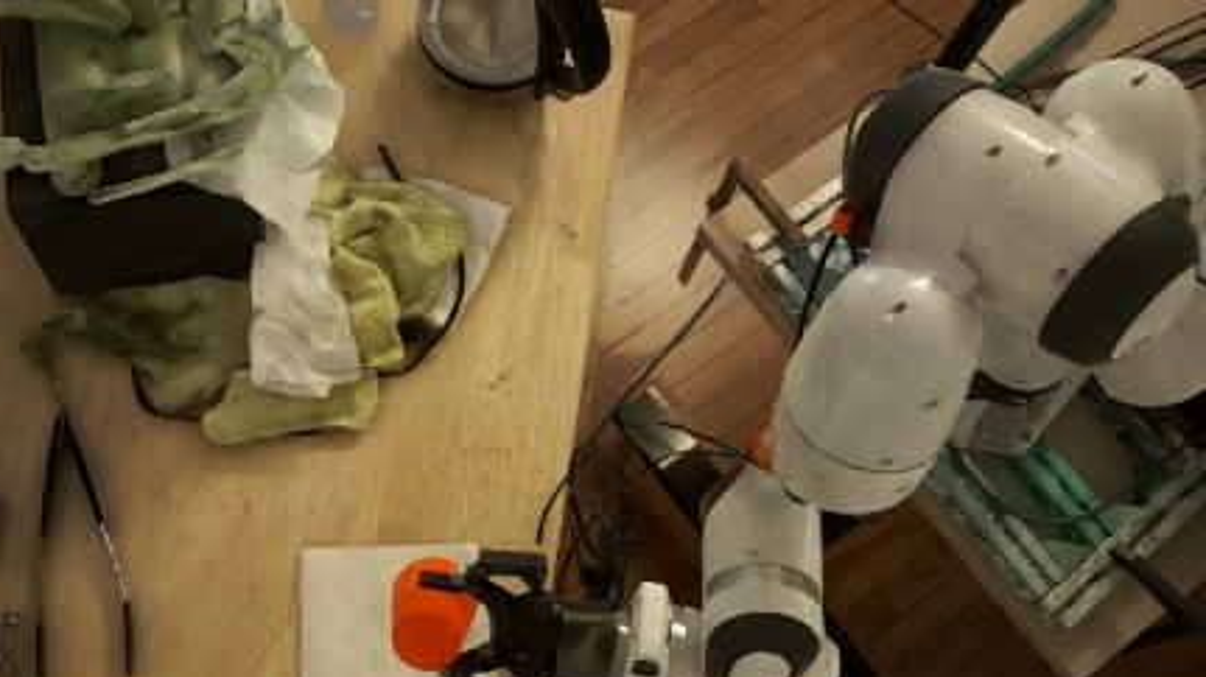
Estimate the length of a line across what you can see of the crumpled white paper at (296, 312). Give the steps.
True size ≈ 8.8 cm
Endpoints: (251, 323), (343, 301)
Size in pixels = sqrt((343 - 251)^2 + (323 - 301)^2) = 95 px
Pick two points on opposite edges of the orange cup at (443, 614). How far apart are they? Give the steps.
True size ≈ 7.2 cm
Endpoints: (392, 614), (475, 614)
Size in pixels = 475 - 392 = 83 px
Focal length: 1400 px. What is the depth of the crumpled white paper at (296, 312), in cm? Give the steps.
Depth = focal length * true size / size in pixels = 1400 * 8.8 / 95 = 129.7 cm
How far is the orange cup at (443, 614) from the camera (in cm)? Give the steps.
Depth = focal length * true size / size in pixels = 1400 * 7.2 / 83 = 121.4 cm
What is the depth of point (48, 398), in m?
1.342
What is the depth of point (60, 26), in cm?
119.3
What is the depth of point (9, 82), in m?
1.217
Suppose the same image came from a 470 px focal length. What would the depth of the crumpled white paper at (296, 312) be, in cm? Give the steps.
Depth = focal length * true size / size in pixels = 470 * 8.8 / 95 = 43.5 cm
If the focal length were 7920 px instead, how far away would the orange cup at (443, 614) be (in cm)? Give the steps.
Depth = focal length * true size / size in pixels = 7920 * 7.2 / 83 = 687.0 cm
